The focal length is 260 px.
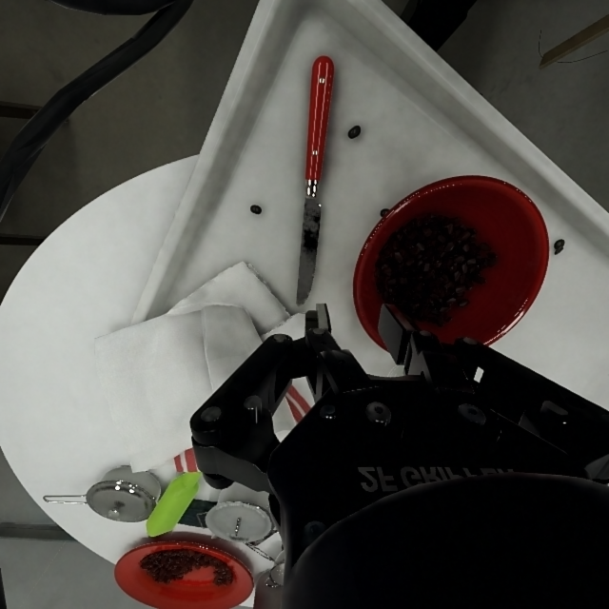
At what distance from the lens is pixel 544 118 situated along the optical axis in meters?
0.826

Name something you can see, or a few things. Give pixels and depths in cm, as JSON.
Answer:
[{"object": "red plate", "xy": [136, 579], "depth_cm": 49.9}, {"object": "steel pan", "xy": [152, 492], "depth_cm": 39.0}, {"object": "red bowl", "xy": [519, 256], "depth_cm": 22.6}, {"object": "round metal cookware", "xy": [112, 498], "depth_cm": 37.4}, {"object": "red handled knife", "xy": [317, 101], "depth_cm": 20.7}]

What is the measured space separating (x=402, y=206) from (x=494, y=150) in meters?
0.107

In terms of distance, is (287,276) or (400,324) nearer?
(400,324)

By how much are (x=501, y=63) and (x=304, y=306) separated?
1051 millimetres

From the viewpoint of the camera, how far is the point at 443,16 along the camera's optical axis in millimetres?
390

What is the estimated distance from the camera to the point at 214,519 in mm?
389

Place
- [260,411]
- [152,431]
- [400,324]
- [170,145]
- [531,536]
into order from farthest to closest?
[170,145] → [152,431] → [400,324] → [260,411] → [531,536]

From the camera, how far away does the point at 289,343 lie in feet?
0.379

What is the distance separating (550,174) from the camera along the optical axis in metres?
0.215

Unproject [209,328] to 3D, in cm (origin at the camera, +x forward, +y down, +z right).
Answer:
(26.2, 2.5, -9.6)

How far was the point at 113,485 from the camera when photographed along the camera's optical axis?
37.0cm

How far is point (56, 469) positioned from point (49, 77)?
1096mm

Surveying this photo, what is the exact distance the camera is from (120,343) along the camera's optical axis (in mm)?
267

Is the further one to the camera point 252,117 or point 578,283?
point 578,283

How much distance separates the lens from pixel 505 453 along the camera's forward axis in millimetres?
70

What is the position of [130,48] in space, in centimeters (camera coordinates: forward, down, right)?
(8.2, -8.1, -5.5)

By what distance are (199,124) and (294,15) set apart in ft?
2.660
